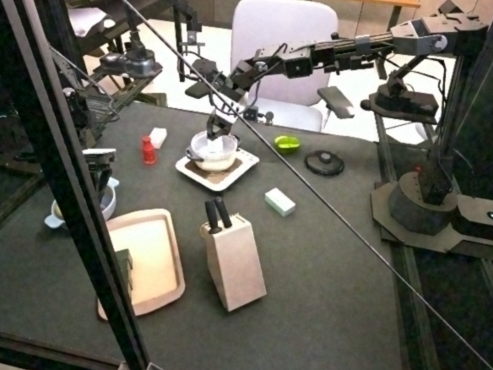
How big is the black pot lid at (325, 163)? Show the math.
Real size ≈ 11.3 cm
Edge pixels: (303, 163), (344, 163)
Size in pixels = 344 − 303 = 41 px
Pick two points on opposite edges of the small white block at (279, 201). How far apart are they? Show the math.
Real size ≈ 7.3 cm
Edge pixels: (268, 191), (291, 212)
Size in pixels = √((291 − 268)² + (212 − 191)²) = 31 px
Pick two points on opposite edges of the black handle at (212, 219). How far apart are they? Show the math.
Real size ≈ 5.8 cm
Edge pixels: (210, 199), (215, 233)
Size in pixels = √((215 − 210)² + (233 − 199)²) = 34 px
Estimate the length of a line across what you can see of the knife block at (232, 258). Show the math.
Real size ≈ 14.0 cm
Edge pixels: (225, 229), (243, 305)
Size in pixels = √((243 − 225)² + (305 − 229)²) = 78 px
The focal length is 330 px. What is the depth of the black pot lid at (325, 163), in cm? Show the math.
Depth = focal length × real size / size in pixels = 330 × 11.3 / 41 = 91.0 cm
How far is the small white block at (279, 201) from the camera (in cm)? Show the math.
Depth = focal length × real size / size in pixels = 330 × 7.3 / 31 = 77.7 cm
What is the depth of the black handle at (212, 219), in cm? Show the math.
Depth = focal length × real size / size in pixels = 330 × 5.8 / 34 = 56.3 cm
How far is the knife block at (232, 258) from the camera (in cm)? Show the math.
Depth = focal length × real size / size in pixels = 330 × 14.0 / 78 = 59.2 cm
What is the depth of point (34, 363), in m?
0.50
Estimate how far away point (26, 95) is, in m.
0.20
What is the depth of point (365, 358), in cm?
53.3
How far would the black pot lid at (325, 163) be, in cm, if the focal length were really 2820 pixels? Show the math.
Depth = focal length × real size / size in pixels = 2820 × 11.3 / 41 = 777.2 cm
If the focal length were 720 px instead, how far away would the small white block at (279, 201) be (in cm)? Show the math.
Depth = focal length × real size / size in pixels = 720 × 7.3 / 31 = 169.5 cm
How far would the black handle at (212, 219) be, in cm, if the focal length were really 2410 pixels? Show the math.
Depth = focal length × real size / size in pixels = 2410 × 5.8 / 34 = 411.1 cm
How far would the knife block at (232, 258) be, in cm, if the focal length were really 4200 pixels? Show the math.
Depth = focal length × real size / size in pixels = 4200 × 14.0 / 78 = 753.8 cm
